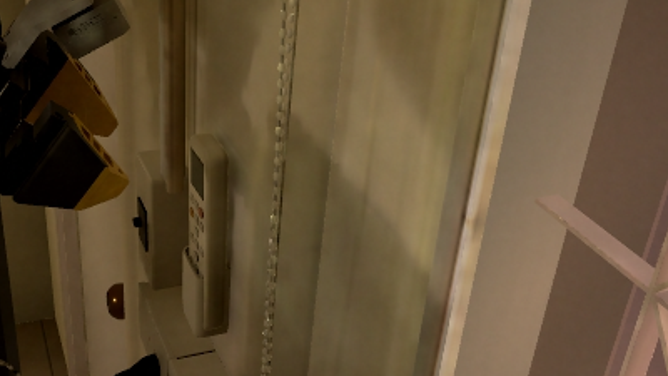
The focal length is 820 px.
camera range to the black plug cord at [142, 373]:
760 millimetres.
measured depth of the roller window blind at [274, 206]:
388 millimetres.
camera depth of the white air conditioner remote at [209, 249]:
643 millimetres.
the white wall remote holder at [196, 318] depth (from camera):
679 millimetres.
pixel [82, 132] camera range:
494 millimetres.
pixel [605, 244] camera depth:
297 millimetres.
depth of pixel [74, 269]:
2077 millimetres.
